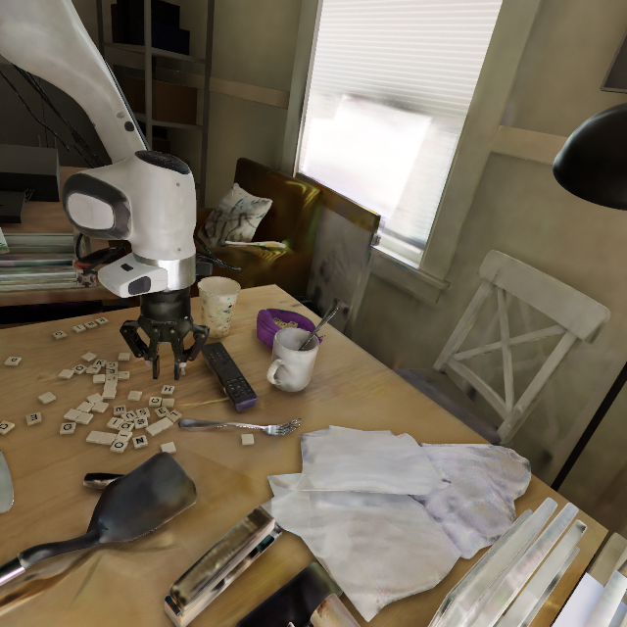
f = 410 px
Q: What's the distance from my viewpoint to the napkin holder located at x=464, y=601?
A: about 32.9 cm
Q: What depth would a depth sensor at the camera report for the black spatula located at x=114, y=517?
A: about 49.8 cm
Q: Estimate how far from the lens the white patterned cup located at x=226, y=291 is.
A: about 92.0 cm
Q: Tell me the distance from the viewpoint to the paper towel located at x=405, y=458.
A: about 63.7 cm
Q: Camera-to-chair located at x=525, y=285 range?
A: about 127.6 cm
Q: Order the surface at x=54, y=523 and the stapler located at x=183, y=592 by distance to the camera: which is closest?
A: the stapler located at x=183, y=592
